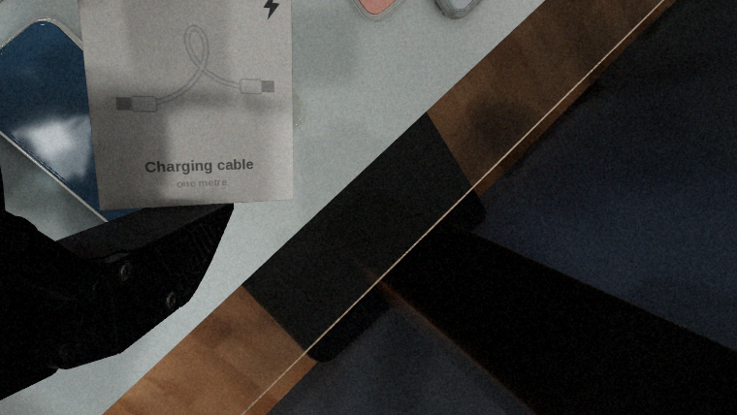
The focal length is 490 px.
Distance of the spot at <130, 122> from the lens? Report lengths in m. I'd say 0.165 m.
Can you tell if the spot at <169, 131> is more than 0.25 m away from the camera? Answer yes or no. no
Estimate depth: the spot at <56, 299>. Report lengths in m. Looks like 0.115 m.
